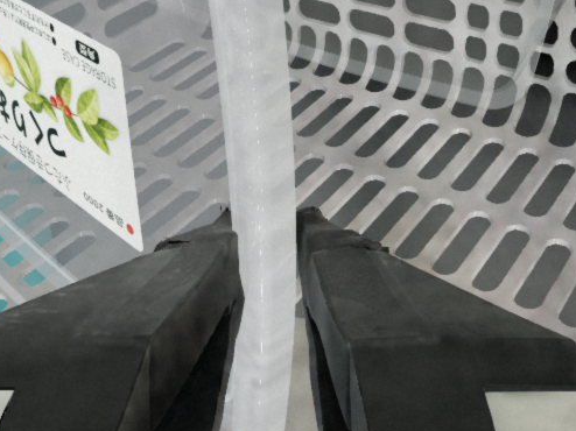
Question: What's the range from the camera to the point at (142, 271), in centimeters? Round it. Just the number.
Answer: 12

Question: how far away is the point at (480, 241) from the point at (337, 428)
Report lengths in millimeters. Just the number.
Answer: 184

